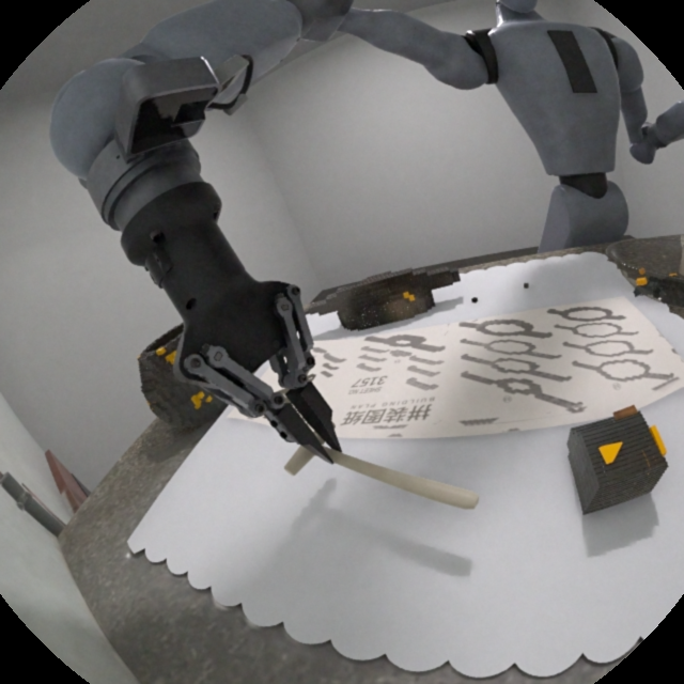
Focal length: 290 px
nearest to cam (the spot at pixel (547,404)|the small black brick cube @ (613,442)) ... small black brick cube @ (613,442)
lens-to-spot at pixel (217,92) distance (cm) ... 8.9
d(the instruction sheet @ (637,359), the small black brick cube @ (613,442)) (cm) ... 13.6
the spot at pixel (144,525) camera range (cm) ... 22.2
